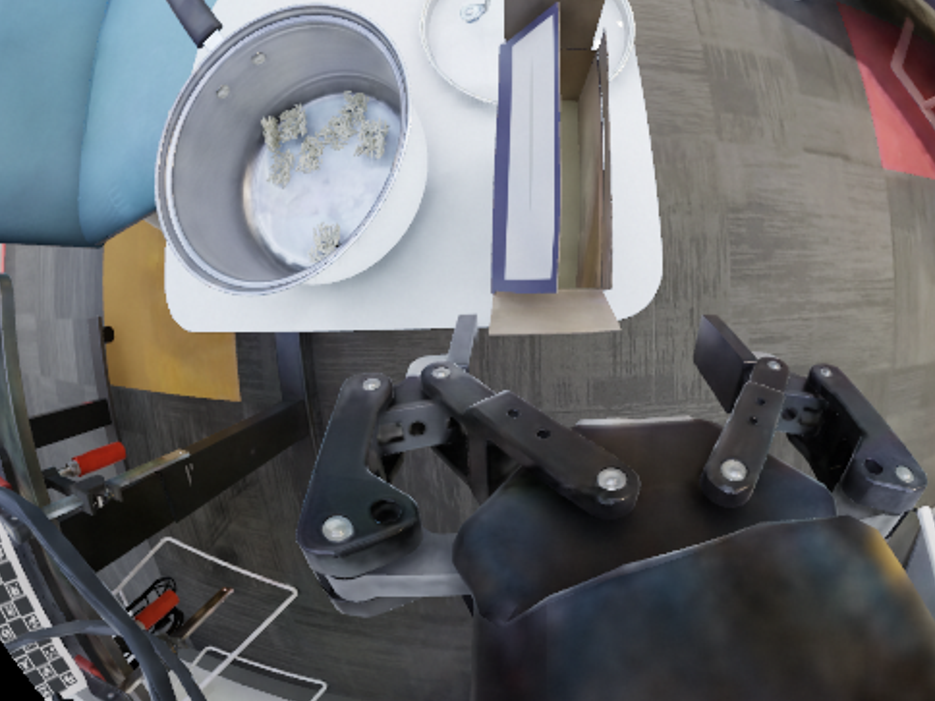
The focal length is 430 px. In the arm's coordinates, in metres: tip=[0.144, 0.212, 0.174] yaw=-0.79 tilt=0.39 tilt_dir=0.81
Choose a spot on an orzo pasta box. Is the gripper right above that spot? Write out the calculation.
Orzo pasta box: at (574, 242)
Where the gripper would land: (558, 310)
Offset right in the picture ≈ 0.001 m
Offset up in the picture ≈ 0.038 m
Picture right, in the arm's axes = (cos(yaw), sin(yaw)) = (cos(-0.79), sin(-0.79)) = (0.704, -0.710)
Picture up, in the arm's axes = (-sin(yaw), cos(yaw)) = (0.710, 0.704)
Move = offset right · picture right + offset up · picture up = 0.001 · (0.704, -0.710) + 0.038 · (0.710, 0.704) = (0.028, 0.026) m
New position = tip + move = (0.144, 0.212) + (0.028, 0.026) = (0.172, 0.238) m
Distance to move = √(0.028² + 0.026²) = 0.038 m
Lined up (within 0.02 m)? 0.038 ≥ 0.02, so no
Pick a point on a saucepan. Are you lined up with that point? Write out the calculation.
Saucepan: at (369, 199)
Where the gripper would land: (558, 310)
Offset right in the picture ≈ -0.133 m
Offset up in the picture ≈ 0.078 m
Picture right, in the arm's axes = (cos(yaw), sin(yaw)) = (cos(-0.79), sin(-0.79)) = (0.704, -0.710)
Picture up, in the arm's axes = (-sin(yaw), cos(yaw)) = (0.710, 0.704)
Move = offset right · picture right + offset up · picture up = -0.133 · (0.704, -0.710) + 0.078 · (0.710, 0.704) = (-0.038, 0.149) m
New position = tip + move = (0.144, 0.212) + (-0.038, 0.149) = (0.106, 0.361) m
Distance to move = √((-0.038)² + 0.149²) = 0.154 m
Lined up (within 0.02 m)? 0.154 ≥ 0.02, so no
